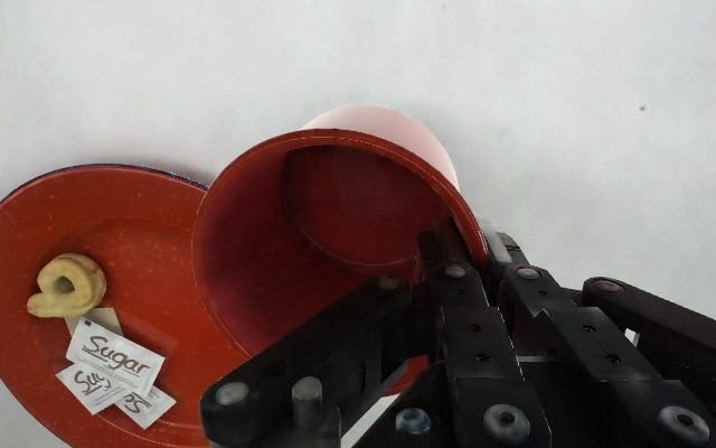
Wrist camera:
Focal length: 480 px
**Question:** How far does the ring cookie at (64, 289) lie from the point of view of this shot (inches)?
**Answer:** The ring cookie at (64, 289) sits about 12.7 inches away.

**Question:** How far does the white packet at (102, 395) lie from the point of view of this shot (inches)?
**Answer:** The white packet at (102, 395) sits about 14.0 inches away.

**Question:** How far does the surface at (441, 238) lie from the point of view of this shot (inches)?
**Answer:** The surface at (441, 238) sits about 5.9 inches away.

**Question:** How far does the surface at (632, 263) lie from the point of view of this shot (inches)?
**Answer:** The surface at (632, 263) sits about 10.8 inches away.

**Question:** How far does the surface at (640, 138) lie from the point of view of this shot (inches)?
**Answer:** The surface at (640, 138) sits about 9.7 inches away.

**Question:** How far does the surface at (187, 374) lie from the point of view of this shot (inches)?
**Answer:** The surface at (187, 374) sits about 13.8 inches away.

